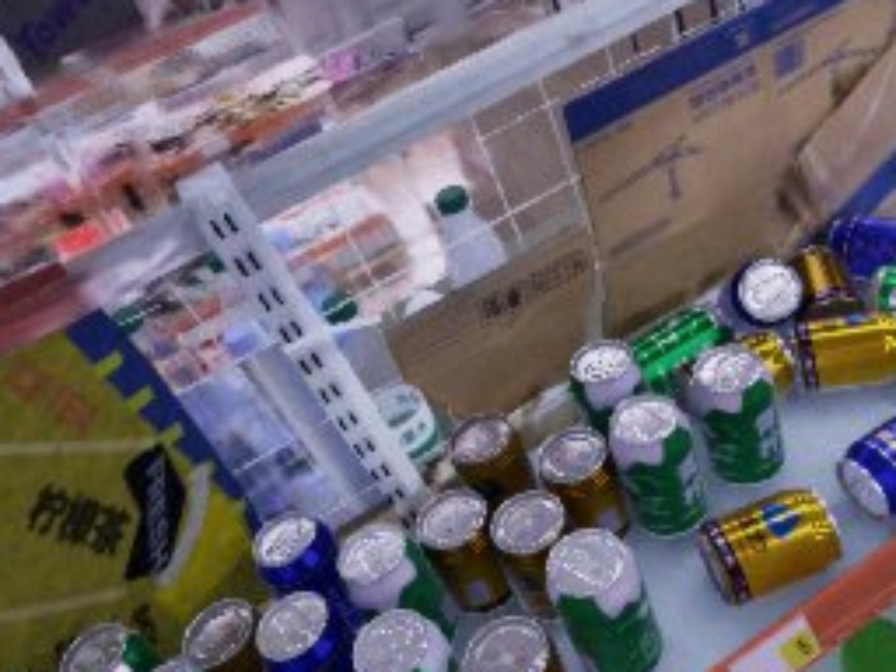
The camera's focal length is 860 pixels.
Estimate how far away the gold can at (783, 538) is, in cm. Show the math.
True span: about 10.5 cm
Edges: (707, 570), (832, 518)
Apparent span = sqrt((832 - 707)^2 + (570 - 518)^2) = 135 px
Depth = focal length * true span / apparent span = 860 * 10.5 / 135 = 66.9 cm
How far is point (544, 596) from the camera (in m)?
0.665
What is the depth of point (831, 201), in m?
0.883
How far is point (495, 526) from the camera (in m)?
0.670
